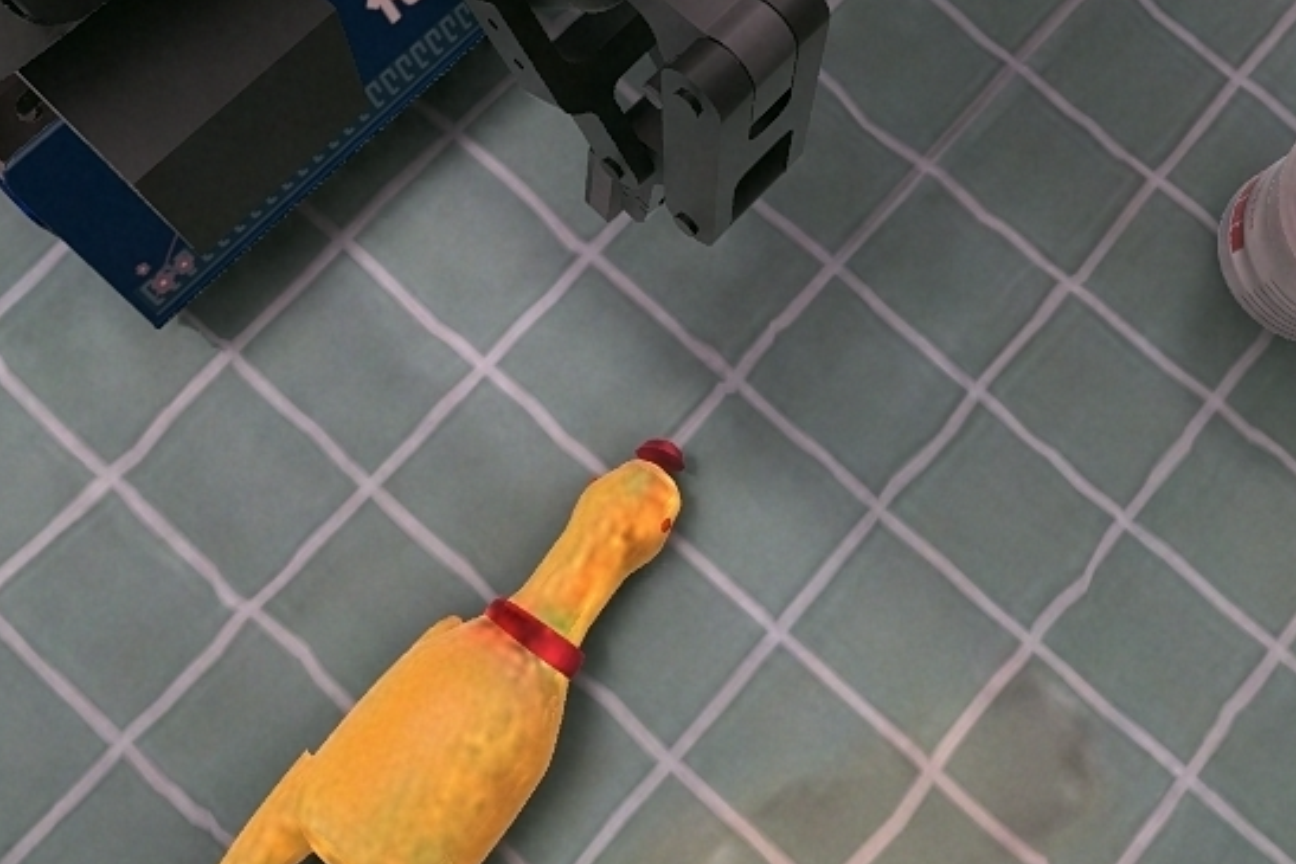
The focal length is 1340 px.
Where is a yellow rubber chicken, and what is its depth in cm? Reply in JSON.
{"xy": [408, 803], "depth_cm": 27.4}
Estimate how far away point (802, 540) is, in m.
0.325
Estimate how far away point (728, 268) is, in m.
0.341
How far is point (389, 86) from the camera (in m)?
0.316
